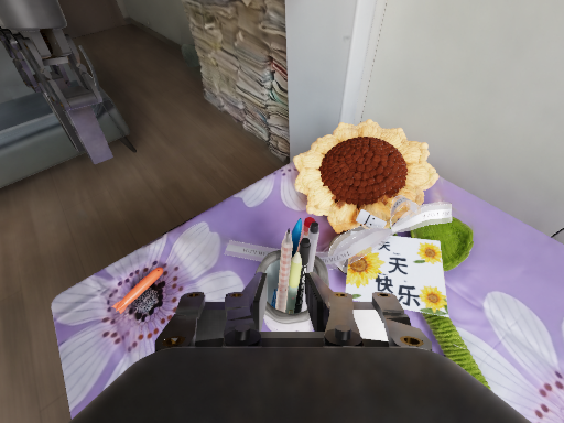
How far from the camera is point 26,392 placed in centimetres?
69.7

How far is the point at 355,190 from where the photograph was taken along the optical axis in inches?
14.10

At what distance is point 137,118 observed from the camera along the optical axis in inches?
62.94

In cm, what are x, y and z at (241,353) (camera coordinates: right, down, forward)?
(-0.9, 3.1, 5.5)

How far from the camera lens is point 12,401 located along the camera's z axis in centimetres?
68.6

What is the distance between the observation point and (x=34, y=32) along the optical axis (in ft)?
0.621

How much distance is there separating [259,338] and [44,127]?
4.638ft

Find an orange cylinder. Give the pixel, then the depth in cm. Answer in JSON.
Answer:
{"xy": [151, 279], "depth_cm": 33.8}

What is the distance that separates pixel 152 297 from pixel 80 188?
1.210m

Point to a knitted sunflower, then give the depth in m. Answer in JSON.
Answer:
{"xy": [356, 160], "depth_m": 0.362}

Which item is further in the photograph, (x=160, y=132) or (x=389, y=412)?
(x=160, y=132)

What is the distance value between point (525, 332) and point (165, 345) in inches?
15.51

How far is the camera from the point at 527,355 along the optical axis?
10.70 inches

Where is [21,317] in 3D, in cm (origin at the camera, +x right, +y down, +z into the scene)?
(-86.8, 35.4, 83.0)

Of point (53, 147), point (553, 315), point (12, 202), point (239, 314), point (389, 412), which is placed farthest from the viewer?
point (12, 202)

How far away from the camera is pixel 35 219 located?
3.607ft

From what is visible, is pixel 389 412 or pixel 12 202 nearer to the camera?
pixel 389 412

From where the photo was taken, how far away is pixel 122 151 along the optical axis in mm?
1384

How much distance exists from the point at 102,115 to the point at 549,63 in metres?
1.459
